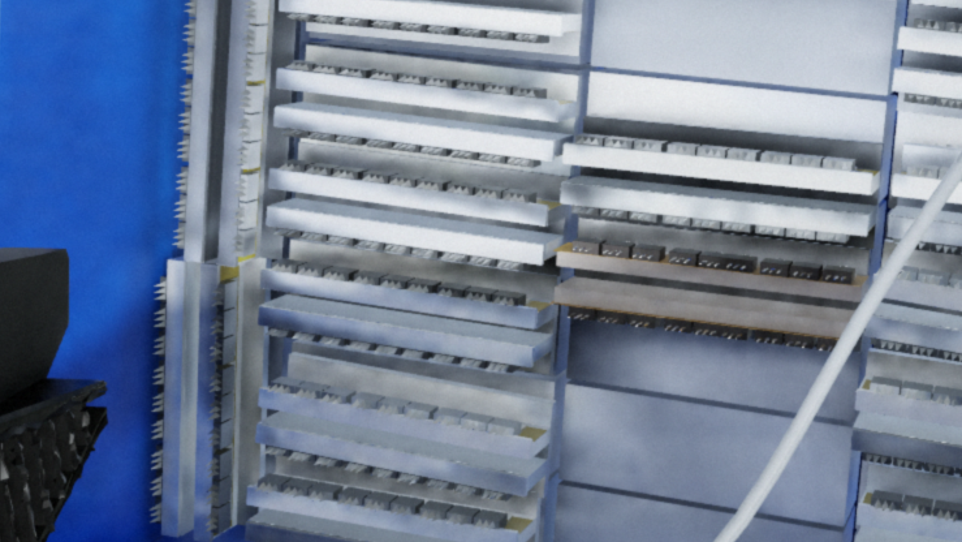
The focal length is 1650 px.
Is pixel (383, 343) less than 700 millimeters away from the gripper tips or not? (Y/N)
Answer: Y
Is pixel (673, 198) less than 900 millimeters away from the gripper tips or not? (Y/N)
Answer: Y
